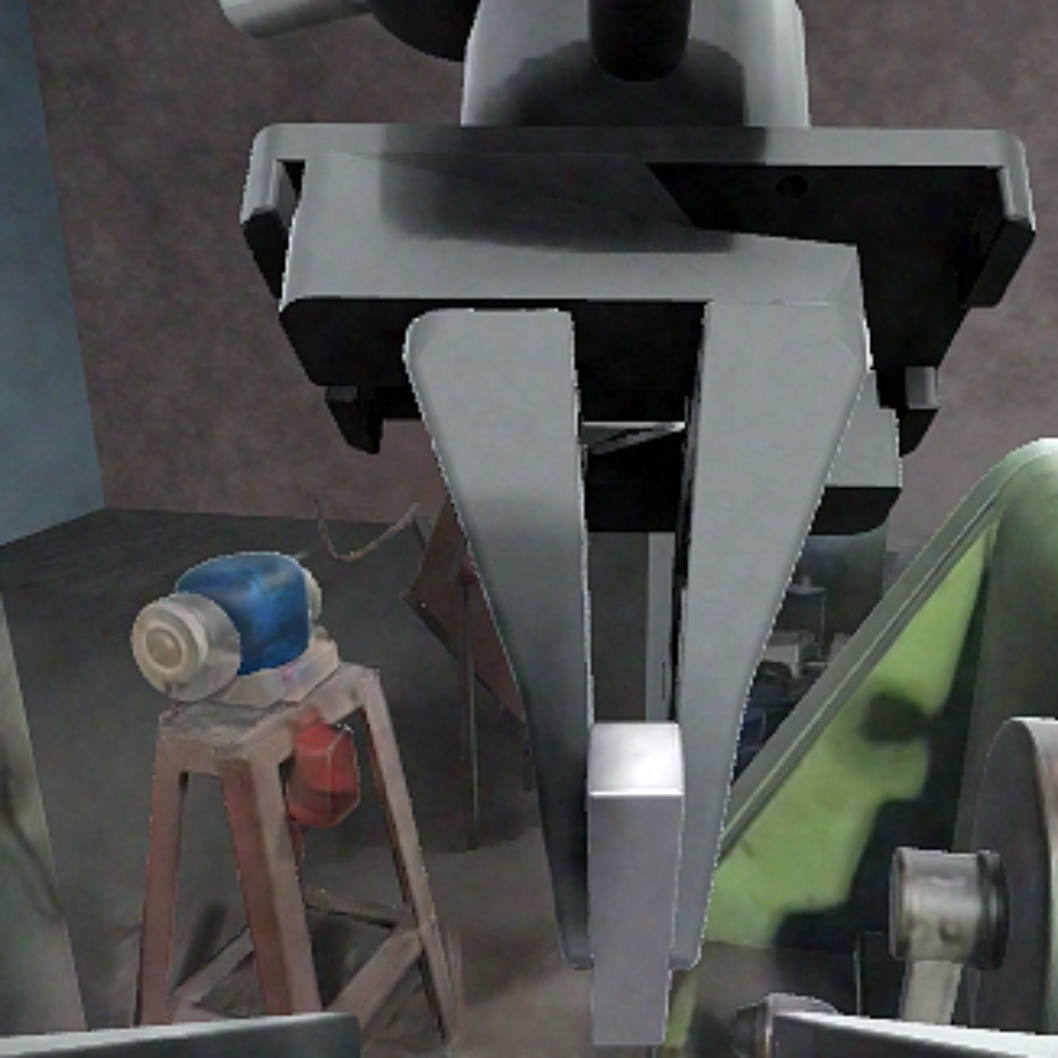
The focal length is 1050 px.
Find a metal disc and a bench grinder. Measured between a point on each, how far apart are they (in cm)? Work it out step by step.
Metal disc: pixel (959, 926), depth ≈ 43.5 cm
Bench grinder: pixel (261, 663), depth ≈ 133.1 cm
Difference in the image plane ≈ 59.3 cm
Depth difference = 133.1 − 43.5 = 89.6 cm
Total distance = √(difference in the image plane² + depth difference²) = √(59.3² + 89.6²) = 107.4 cm
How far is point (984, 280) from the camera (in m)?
0.14
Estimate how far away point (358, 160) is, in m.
0.13
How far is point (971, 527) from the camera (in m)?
0.70
